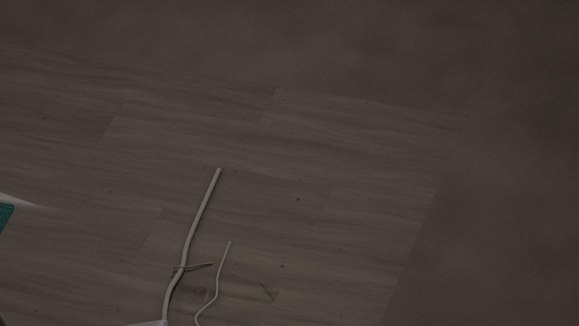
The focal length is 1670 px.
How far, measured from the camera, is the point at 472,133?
3703 mm

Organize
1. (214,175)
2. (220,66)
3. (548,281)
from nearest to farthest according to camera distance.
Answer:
(548,281) → (214,175) → (220,66)

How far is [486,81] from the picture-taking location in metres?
3.825

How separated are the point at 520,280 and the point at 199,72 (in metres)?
1.014

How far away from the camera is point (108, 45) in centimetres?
408.6

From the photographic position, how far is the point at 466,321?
3.309 meters

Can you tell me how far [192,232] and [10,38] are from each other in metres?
0.889

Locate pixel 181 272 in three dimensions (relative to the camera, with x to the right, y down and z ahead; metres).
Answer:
(-0.226, 0.227, 3.483)

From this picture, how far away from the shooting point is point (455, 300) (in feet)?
10.999

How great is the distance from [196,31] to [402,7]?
50.3 cm

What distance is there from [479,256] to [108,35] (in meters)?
1.192

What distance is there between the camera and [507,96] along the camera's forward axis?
148.78 inches

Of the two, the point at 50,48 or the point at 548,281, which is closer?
the point at 548,281

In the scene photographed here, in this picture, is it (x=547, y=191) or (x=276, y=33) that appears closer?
(x=547, y=191)

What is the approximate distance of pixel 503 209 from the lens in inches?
138.65

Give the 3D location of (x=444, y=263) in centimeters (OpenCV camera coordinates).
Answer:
(31.9, 20.5, 342.9)

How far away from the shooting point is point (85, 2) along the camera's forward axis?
13.864 ft

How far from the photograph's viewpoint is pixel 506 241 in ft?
11.333

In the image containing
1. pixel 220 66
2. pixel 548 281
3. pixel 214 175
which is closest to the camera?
pixel 548 281

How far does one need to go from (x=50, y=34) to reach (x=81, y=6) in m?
0.125

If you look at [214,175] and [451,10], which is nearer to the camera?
[214,175]

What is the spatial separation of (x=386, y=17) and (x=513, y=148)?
56.1 centimetres

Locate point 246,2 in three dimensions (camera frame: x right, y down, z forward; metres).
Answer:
(-0.106, -0.398, 4.147)
